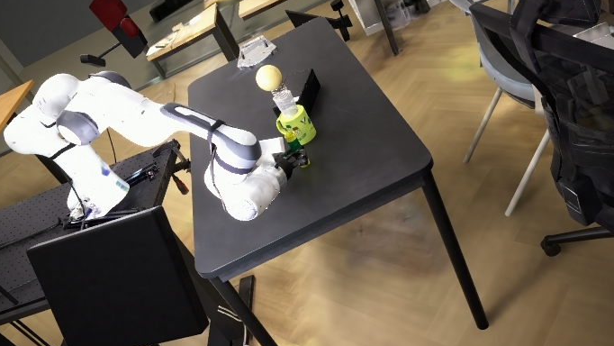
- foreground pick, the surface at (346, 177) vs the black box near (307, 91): the surface at (346, 177)
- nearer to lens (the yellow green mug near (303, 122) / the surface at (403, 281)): the yellow green mug near (303, 122)
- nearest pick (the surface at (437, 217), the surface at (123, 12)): the surface at (437, 217)
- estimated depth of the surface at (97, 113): 1.30 m
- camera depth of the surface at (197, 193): 1.73 m
